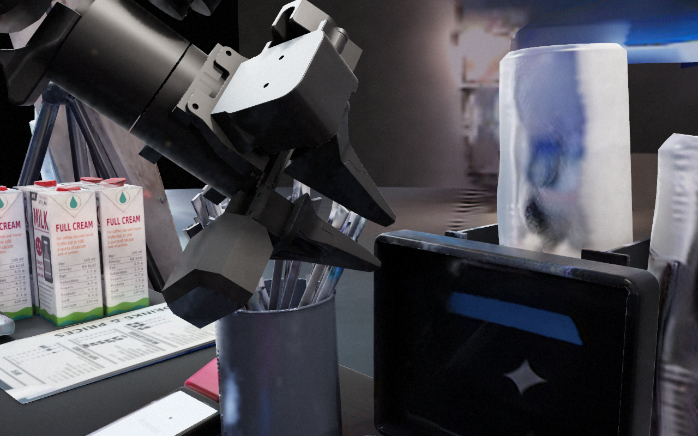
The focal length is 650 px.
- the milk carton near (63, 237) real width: 3.8 inches
